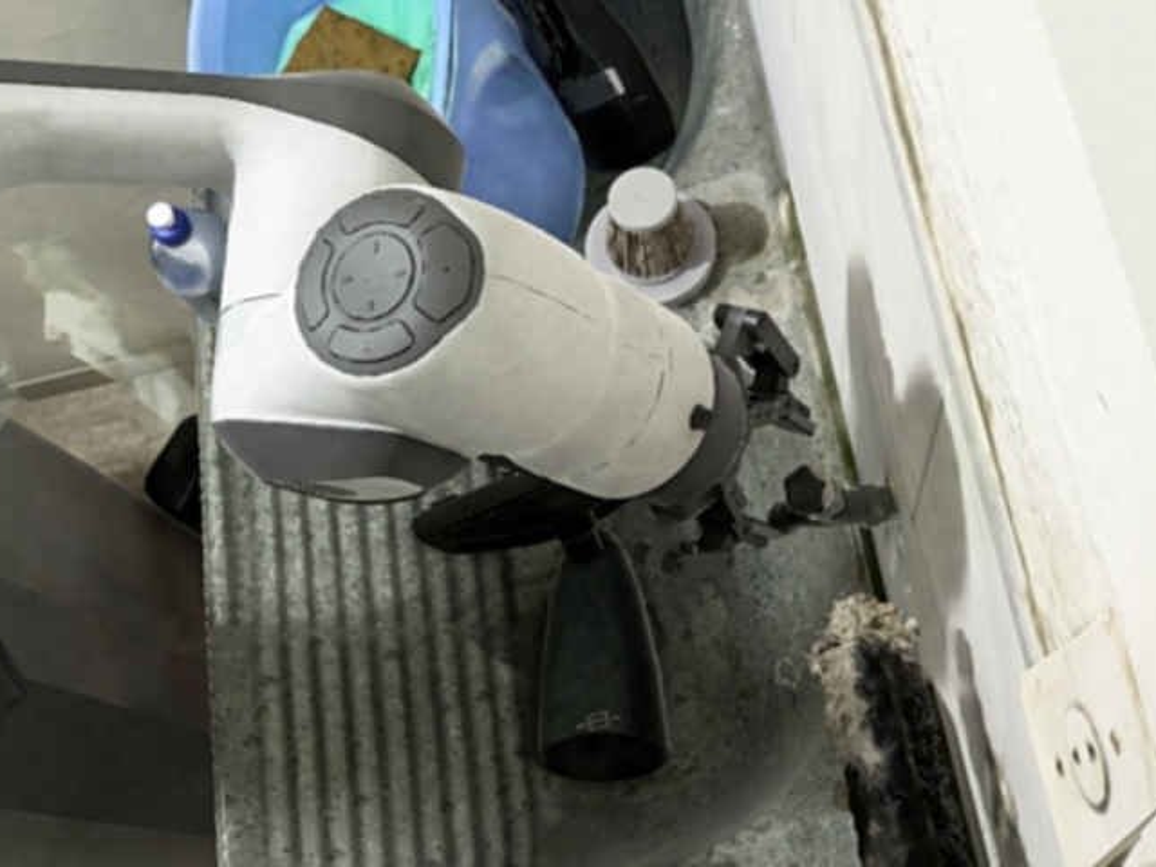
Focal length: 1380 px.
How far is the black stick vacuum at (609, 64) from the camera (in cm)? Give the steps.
True size ≈ 8.2 cm
Opposite edges: (554, 93), (641, 49)
Apparent size = √((641 − 554)² + (93 − 49)²) = 97 px
Depth = focal length × true size / apparent size = 1380 × 8.2 / 97 = 116.7 cm
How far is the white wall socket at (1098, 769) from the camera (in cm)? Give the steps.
True size ≈ 6.6 cm
Opposite edges: (1065, 644), (1120, 852)
Apparent size = √((1120 − 1065)² + (852 − 644)²) = 215 px
Depth = focal length × true size / apparent size = 1380 × 6.6 / 215 = 42.4 cm
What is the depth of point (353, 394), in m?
0.487
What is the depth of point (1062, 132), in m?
0.364
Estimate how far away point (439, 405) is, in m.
0.483
